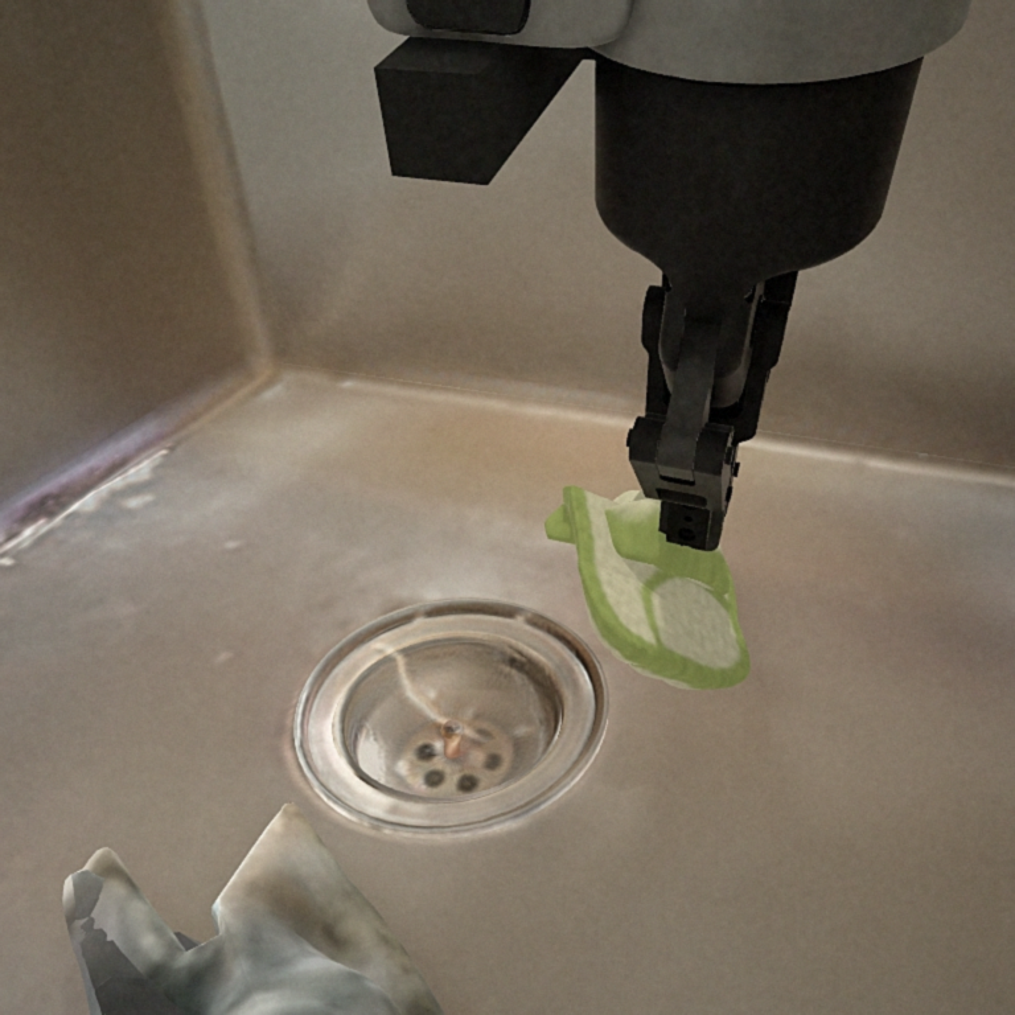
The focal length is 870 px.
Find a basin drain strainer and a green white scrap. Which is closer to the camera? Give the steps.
Basin drain strainer: at (492, 699), depth ≈ 36.5 cm
Green white scrap: at (693, 617), depth ≈ 32.0 cm
Depths: 32.0 < 36.5
Closer: green white scrap
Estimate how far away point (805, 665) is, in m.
0.322
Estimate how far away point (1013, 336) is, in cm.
36.6
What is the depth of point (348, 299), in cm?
50.3
